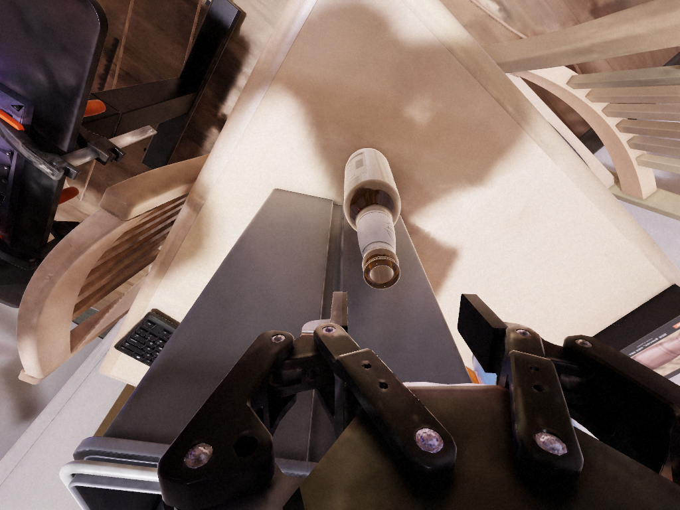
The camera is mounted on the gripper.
How far is the wooden chair seen at (75, 267) from where the picture was taken? In millimetres, please. Reply in plain English.
Answer: It's 413 millimeters away.
Depth reading at point (342, 62)? In millimetres, please. Reply in plain English.
Answer: Point (342, 62) sits about 345 millimeters away.
How much distance separates the camera from the glass bottle seen at (361, 206)? In millimetres, please. Reply in plain English.
Answer: Depth: 282 millimeters.
